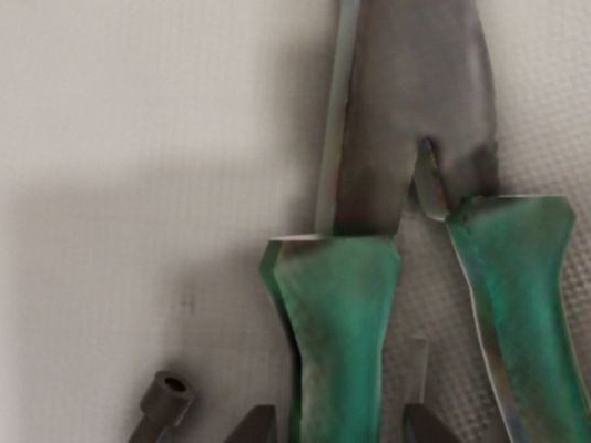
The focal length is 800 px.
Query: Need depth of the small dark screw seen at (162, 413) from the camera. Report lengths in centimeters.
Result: Approximately 12.9 cm
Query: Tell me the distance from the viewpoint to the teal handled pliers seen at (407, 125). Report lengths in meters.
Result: Approximately 0.107 m
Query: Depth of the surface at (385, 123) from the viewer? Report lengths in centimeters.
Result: Approximately 10.6 cm
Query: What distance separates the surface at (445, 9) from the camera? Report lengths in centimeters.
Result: Approximately 10.8 cm
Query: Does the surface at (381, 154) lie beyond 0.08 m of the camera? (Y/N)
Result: Y
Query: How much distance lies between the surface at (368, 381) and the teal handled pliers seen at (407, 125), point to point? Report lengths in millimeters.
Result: Approximately 34 mm
